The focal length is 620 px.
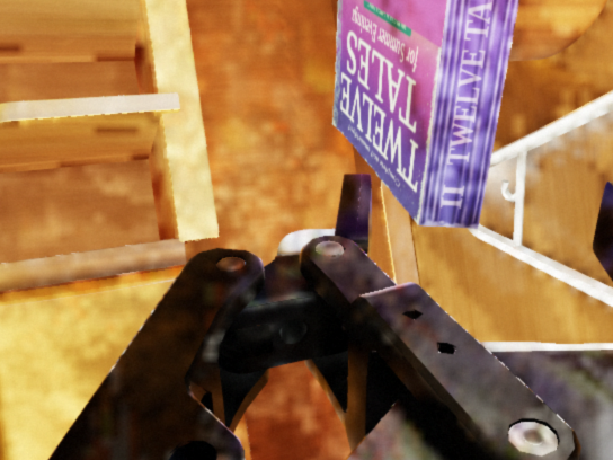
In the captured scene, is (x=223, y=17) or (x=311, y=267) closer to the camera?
(x=311, y=267)

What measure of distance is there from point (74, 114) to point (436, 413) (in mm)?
235

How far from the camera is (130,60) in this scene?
1.386 ft

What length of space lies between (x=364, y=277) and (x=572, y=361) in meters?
0.037

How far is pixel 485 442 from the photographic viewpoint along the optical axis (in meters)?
0.072

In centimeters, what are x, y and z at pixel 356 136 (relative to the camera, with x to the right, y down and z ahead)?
(2.5, -4.5, 30.3)

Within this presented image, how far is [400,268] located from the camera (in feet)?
1.394

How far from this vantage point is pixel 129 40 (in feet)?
1.251

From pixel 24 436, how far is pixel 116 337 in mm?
46

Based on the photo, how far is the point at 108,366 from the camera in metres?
0.262

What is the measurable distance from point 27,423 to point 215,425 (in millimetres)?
199

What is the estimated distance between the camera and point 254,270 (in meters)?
0.116

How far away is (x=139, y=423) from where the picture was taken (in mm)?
84

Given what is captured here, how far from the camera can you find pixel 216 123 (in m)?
0.439

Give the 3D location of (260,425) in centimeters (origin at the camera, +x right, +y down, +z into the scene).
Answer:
(-2.8, 13.3, 43.9)

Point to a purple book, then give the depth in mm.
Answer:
(398, 19), 236 mm

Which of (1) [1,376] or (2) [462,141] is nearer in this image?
(2) [462,141]

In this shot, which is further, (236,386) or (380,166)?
(380,166)
